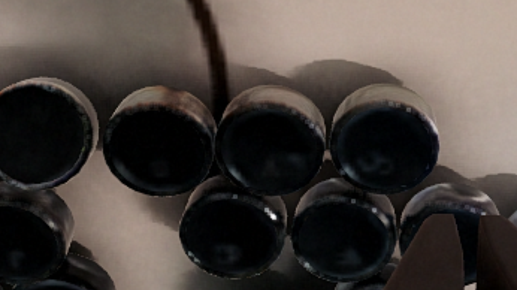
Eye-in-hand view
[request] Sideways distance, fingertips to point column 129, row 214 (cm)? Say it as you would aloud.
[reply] left: five centimetres
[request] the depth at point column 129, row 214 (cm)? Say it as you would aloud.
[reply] seventeen centimetres
